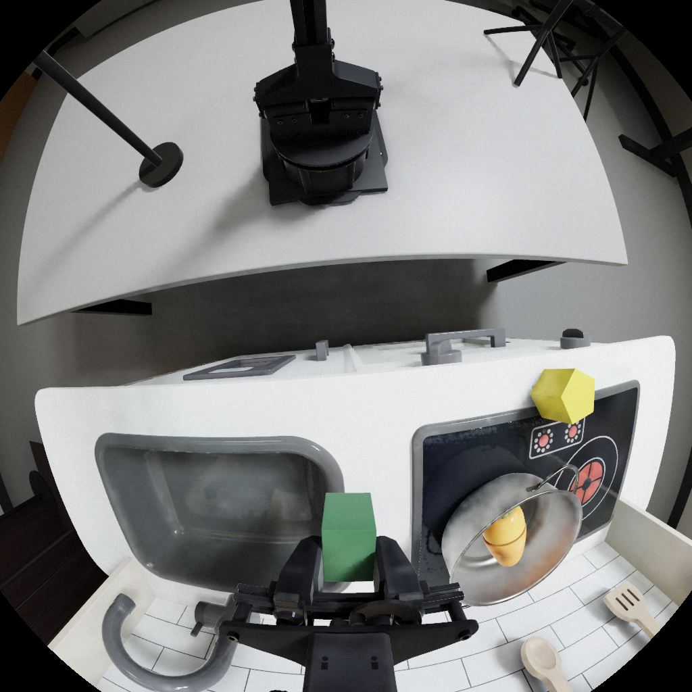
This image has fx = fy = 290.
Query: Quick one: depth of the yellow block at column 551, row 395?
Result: 17.1 cm.
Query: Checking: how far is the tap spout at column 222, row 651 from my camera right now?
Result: 13.5 cm.
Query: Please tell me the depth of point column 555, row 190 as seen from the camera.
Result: 30.6 cm.
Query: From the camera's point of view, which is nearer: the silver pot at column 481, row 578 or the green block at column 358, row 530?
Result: The green block.
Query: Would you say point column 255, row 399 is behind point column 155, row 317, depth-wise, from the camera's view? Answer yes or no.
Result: No.
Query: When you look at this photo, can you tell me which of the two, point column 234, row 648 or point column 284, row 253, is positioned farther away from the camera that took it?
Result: Point column 284, row 253.
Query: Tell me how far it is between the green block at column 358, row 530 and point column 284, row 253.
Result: 27.8 cm.
